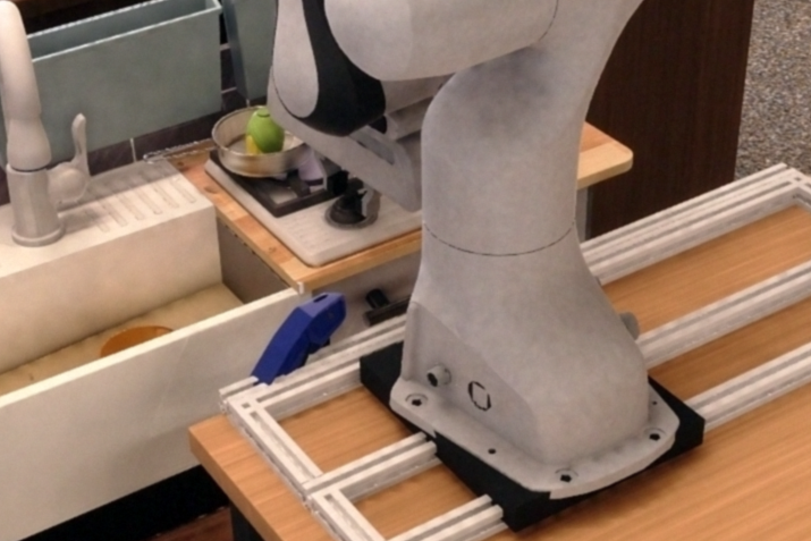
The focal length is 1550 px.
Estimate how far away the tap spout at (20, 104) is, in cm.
132.7
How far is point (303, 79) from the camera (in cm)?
114.6
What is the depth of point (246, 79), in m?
1.531
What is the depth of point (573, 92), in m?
1.031
